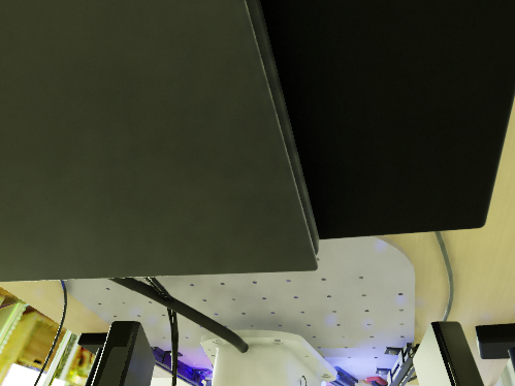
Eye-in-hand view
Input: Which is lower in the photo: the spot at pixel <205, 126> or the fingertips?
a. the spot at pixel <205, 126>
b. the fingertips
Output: b
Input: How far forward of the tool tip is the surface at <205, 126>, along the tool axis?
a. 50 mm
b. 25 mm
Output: a
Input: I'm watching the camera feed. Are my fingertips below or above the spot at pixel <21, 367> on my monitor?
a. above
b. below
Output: a
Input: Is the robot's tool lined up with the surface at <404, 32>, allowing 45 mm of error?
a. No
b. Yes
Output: a
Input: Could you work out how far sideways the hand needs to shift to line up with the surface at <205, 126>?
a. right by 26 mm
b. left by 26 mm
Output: b
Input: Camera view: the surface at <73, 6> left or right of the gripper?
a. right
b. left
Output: b
